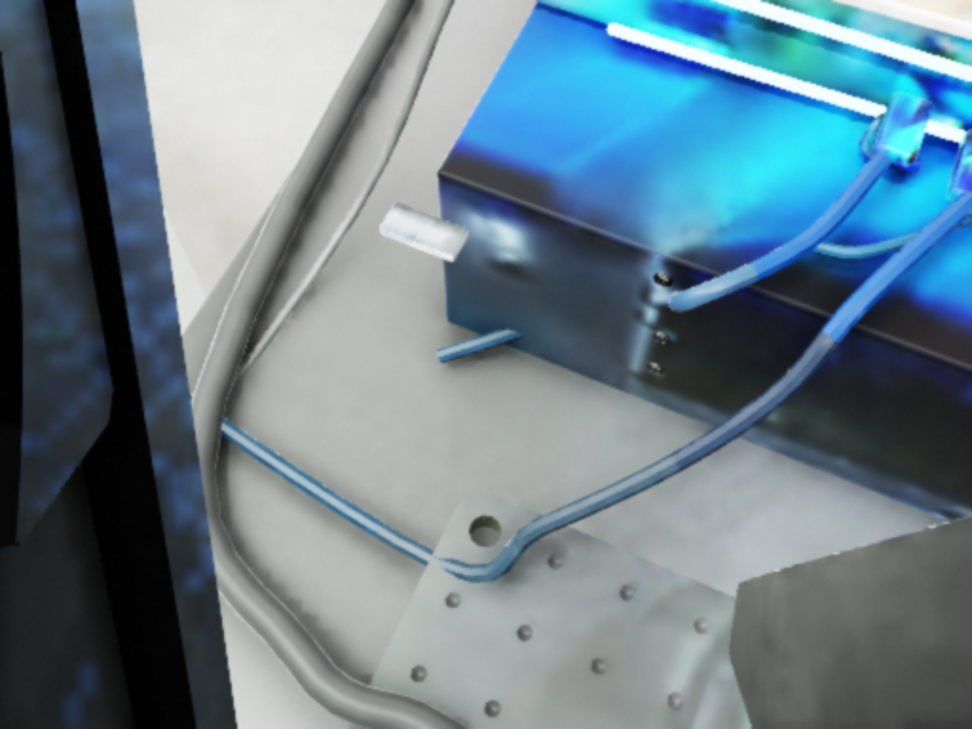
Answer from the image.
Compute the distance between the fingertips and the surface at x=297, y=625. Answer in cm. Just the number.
20.0
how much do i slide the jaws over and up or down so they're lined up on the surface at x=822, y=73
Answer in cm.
right: 10.7 and up: 3.2
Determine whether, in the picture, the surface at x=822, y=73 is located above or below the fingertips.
above
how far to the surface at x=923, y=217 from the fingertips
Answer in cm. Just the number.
22.9
